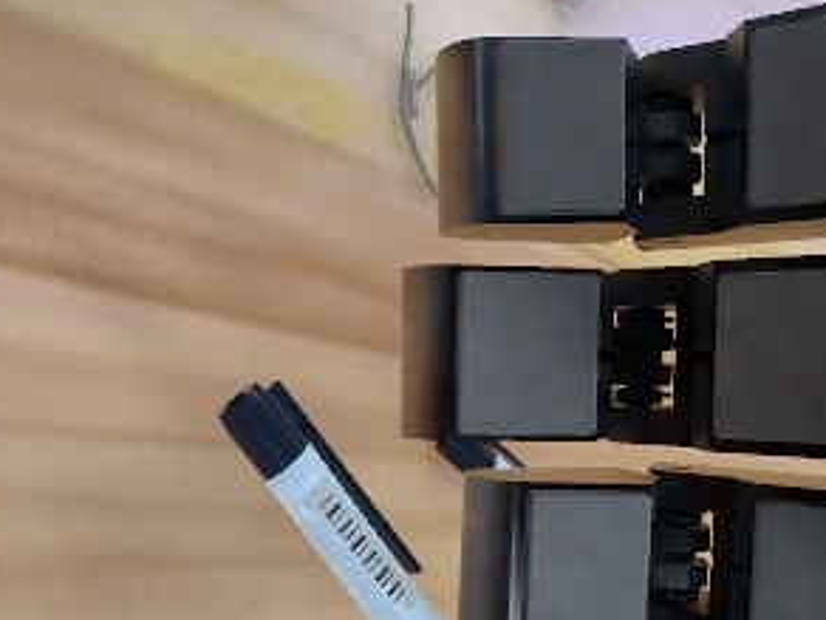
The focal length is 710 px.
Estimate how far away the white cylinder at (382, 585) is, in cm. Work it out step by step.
Physical size ≈ 1.2 cm
Edges: (359, 604), (415, 560)
Apparent size = √((415 − 359)² + (604 − 560)²) = 71 px
Distance = focal length × physical size ÷ apparent size = 710 × 1.2 ÷ 71 = 12.0 cm
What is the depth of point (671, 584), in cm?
12.7
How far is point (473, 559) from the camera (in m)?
0.118
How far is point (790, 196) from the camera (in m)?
0.105
